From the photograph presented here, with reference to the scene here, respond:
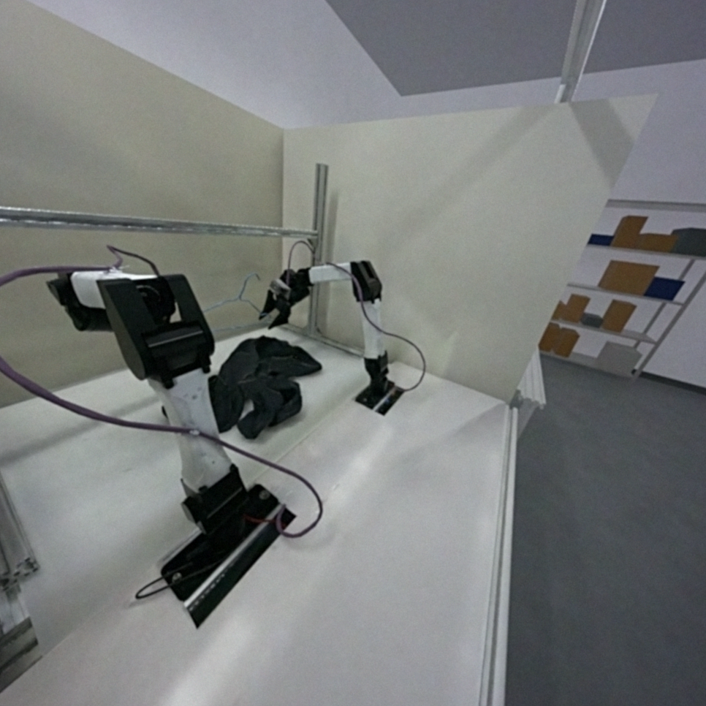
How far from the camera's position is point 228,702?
1.051 ft

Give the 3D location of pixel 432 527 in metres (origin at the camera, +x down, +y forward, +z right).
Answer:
(0.362, 0.549, 0.164)

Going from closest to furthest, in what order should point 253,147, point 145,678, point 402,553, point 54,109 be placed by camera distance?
point 145,678, point 402,553, point 54,109, point 253,147

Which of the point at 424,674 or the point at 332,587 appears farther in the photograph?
the point at 332,587

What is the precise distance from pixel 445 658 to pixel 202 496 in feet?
1.40

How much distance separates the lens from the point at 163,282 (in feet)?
1.12

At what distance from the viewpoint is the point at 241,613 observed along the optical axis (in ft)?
1.28

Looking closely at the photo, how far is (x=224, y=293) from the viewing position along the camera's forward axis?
118.3 cm

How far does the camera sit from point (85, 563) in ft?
1.39

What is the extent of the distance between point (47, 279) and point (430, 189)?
1.23m

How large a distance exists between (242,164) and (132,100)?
1.243 ft

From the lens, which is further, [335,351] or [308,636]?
[335,351]

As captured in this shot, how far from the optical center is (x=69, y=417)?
2.235 feet

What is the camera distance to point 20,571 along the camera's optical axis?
38.5 cm

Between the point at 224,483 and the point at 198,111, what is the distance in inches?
46.95

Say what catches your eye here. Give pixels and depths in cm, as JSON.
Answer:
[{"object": "black trousers", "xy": [260, 386], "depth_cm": 75.4}]

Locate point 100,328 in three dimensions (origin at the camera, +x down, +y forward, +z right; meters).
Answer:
(-0.049, 0.472, -0.479)

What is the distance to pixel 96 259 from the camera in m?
0.78
